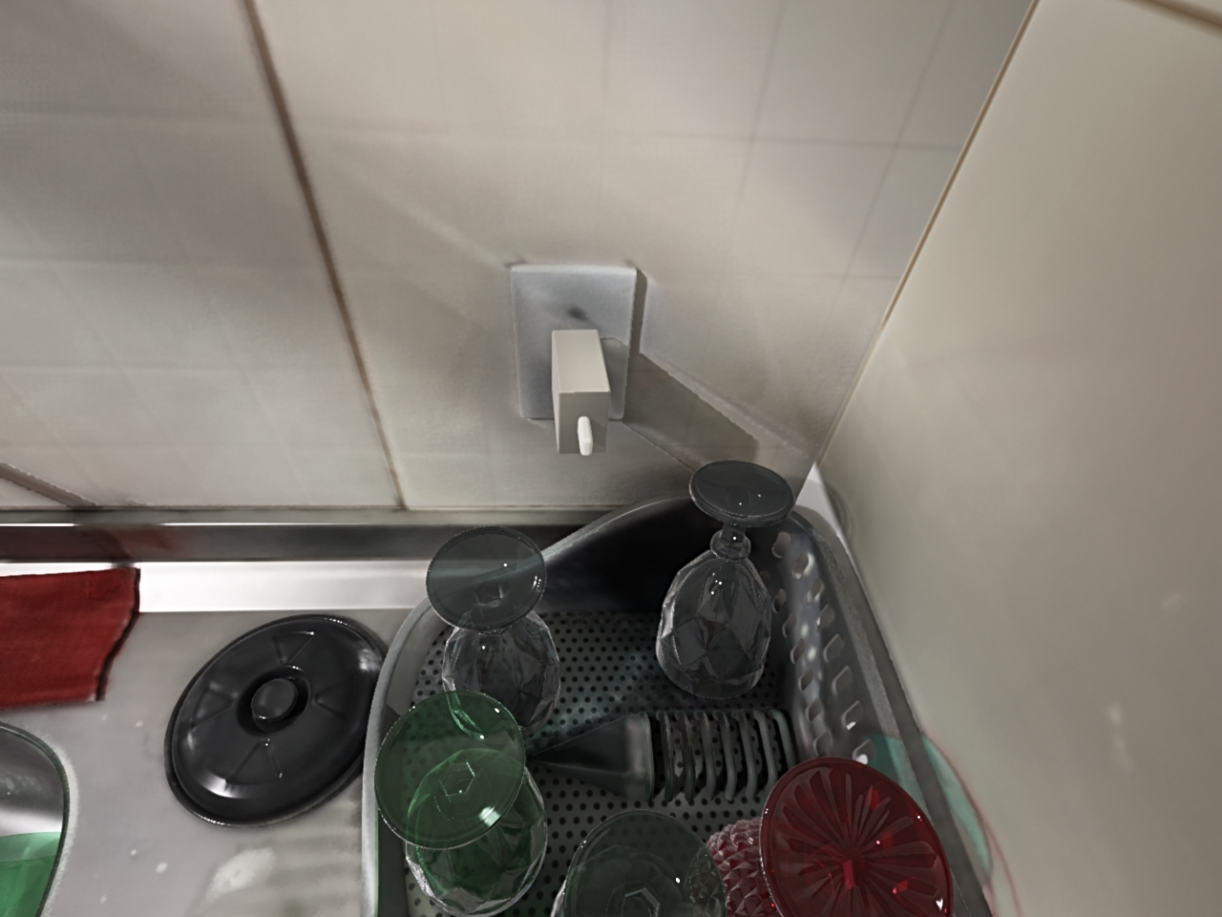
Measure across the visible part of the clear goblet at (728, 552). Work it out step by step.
Actual size ≈ 16.5 cm
Edge pixels: (702, 696), (746, 461)
Size in the image = √((746 - 702)² + (696 - 461)²) = 239 px
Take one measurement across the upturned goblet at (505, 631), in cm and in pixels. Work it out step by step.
Actual size ≈ 6.3 cm
Edge pixels: (447, 640), (546, 626)
Size in the image = √((546 - 447)² + (640 - 626)²) = 100 px
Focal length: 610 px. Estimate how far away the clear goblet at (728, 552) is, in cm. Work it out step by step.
Depth = focal length × actual size / size in the image = 610 × 16.5 / 239 = 42.1 cm
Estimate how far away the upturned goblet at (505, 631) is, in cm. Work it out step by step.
Depth = focal length × actual size / size in the image = 610 × 6.3 / 100 = 38.4 cm
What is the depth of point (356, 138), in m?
0.281
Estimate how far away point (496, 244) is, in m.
0.322
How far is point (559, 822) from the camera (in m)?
0.385
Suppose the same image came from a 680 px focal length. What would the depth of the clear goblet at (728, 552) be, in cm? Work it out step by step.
Depth = focal length × actual size / size in the image = 680 × 16.5 / 239 = 46.9 cm
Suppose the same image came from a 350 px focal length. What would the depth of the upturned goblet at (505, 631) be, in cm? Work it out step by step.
Depth = focal length × actual size / size in the image = 350 × 6.3 / 100 = 22.1 cm
